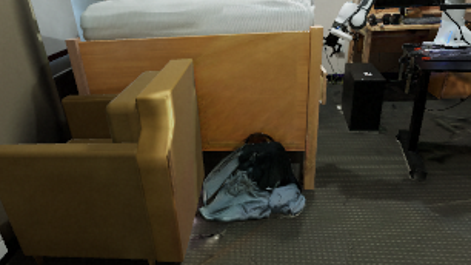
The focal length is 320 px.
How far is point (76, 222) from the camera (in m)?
1.444
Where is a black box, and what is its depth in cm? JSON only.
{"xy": [357, 113], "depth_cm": 269.4}
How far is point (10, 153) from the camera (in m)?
1.326
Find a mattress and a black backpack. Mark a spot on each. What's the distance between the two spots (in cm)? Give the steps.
Mattress: pixel (207, 16), depth: about 179.6 cm
Black backpack: pixel (268, 161), depth: about 194.9 cm
Offset in the image plane: about 90.1 cm
Depth offset = 194.9 - 179.6 = 15.3 cm
Total distance = sqrt(offset in the image plane^2 + depth offset^2) = sqrt(90.1^2 + 15.3^2) = 91.4 cm
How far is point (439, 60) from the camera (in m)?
1.898
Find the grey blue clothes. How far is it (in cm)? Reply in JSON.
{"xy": [225, 190], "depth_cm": 193.3}
